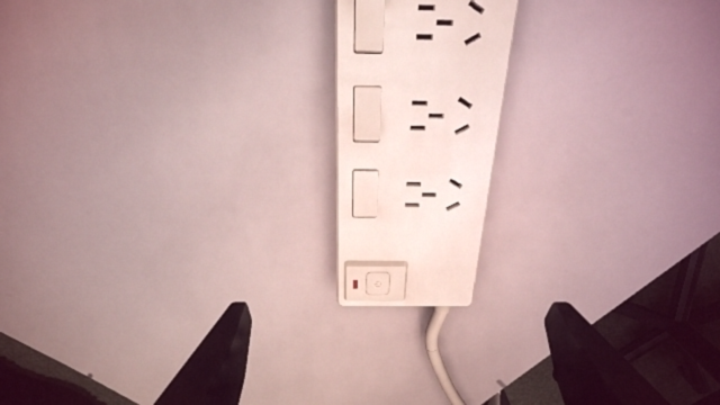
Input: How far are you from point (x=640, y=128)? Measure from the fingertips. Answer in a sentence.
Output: From the end effector fingertips to point (x=640, y=128) it is 0.214m.
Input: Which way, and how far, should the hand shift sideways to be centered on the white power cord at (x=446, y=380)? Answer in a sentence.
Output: Taken left-right from the claw, the white power cord at (x=446, y=380) is located 0.054m to the right.
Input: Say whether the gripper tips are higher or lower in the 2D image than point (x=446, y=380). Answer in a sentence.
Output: The gripper tips are higher in the 2D image.
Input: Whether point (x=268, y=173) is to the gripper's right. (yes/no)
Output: No
